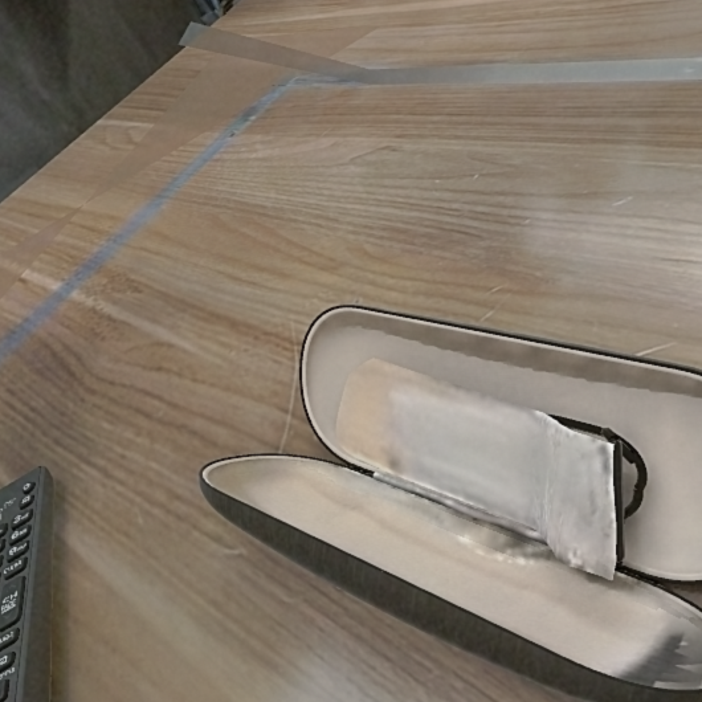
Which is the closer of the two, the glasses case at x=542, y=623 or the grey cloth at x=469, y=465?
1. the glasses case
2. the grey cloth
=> 1. the glasses case
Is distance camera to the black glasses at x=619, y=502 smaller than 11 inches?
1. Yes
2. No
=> 1. Yes
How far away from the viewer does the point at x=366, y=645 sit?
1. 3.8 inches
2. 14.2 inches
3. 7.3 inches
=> 3. 7.3 inches
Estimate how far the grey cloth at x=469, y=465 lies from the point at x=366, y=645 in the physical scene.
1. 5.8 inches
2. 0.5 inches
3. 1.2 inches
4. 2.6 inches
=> 4. 2.6 inches
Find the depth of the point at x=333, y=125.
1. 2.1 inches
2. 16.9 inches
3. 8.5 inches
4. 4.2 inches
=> 2. 16.9 inches
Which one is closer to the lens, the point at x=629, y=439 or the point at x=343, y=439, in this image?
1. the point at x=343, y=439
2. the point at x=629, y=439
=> 2. the point at x=629, y=439
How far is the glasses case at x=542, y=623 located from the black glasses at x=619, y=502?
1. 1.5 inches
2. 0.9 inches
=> 1. 1.5 inches
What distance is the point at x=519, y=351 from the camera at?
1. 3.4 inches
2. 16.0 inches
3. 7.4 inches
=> 3. 7.4 inches
